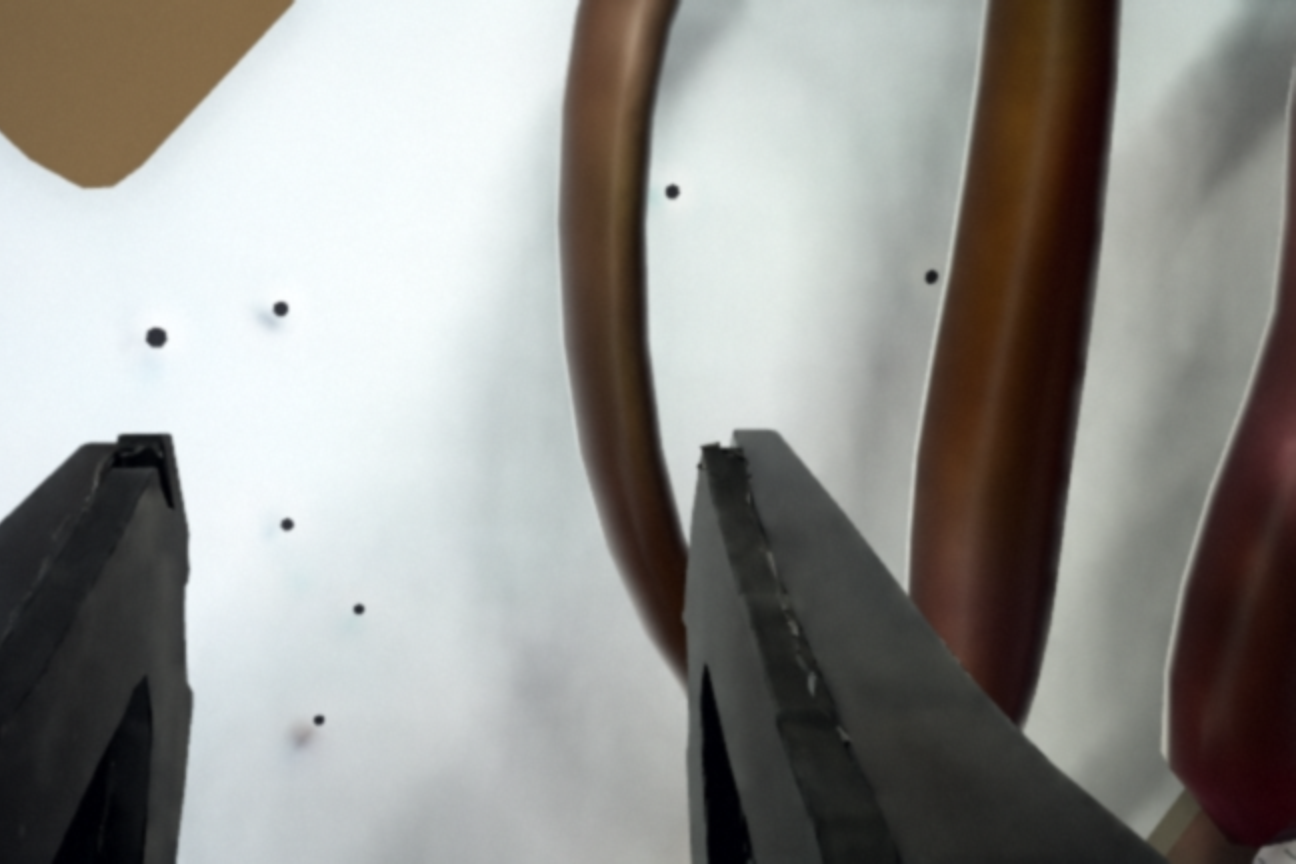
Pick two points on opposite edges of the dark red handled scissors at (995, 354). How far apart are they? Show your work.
Actual size ≈ 1.4 cm
Edge pixels: (932, 346), (1085, 367)
Size in pixels = sqrt((1085 - 932)^2 + (367 - 346)^2) = 154 px
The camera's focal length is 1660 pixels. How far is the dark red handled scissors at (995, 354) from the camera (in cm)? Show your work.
Depth = focal length * actual size / size in pixels = 1660 * 1.4 / 154 = 15.1 cm
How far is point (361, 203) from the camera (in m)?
0.181
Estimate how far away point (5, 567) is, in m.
0.082
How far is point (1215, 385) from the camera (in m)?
0.209
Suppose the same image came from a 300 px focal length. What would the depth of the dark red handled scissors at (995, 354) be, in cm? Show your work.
Depth = focal length * actual size / size in pixels = 300 * 1.4 / 154 = 2.7 cm
